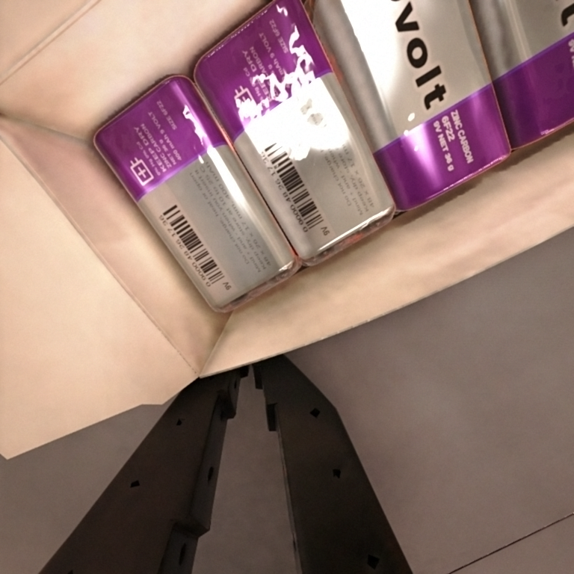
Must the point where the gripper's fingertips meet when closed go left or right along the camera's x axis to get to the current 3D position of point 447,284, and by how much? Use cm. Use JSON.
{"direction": "right", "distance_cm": 2.1}

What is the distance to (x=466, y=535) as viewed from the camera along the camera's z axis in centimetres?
11.3

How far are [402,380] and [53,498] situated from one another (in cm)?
15.1

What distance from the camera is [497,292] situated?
0.081m

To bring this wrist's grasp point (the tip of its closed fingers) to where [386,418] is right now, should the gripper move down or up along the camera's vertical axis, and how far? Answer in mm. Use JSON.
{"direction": "down", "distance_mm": 36}

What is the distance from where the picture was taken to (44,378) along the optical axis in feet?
0.135

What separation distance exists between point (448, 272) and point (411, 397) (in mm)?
66

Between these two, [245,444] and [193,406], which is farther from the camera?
[245,444]

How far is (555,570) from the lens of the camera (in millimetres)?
120

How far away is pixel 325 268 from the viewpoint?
0.226ft

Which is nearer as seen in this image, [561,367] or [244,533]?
[561,367]

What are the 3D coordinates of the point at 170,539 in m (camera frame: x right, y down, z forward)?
(-0.016, 0.034, 0.035)

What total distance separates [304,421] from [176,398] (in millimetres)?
25

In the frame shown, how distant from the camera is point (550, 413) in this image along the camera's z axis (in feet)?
0.309

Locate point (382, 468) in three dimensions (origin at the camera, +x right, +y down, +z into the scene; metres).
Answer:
(0.038, 0.073, 0.102)

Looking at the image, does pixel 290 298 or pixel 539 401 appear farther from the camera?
pixel 539 401

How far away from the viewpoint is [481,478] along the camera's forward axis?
104 millimetres

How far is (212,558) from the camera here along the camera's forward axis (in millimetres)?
118

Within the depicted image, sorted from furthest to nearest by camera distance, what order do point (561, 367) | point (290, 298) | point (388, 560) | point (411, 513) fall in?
point (411, 513)
point (561, 367)
point (290, 298)
point (388, 560)

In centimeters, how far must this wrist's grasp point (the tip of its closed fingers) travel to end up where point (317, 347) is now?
1.8

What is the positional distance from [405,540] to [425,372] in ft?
0.286

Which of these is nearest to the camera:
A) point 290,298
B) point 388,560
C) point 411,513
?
point 388,560

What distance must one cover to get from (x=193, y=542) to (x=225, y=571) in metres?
0.120

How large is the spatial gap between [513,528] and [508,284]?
0.115 m

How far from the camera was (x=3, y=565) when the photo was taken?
120 millimetres

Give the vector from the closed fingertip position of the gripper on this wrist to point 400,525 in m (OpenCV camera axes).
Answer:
(0.044, 0.091, 0.040)

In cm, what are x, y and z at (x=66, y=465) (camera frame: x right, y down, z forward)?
(-8.8, 7.1, 10.2)
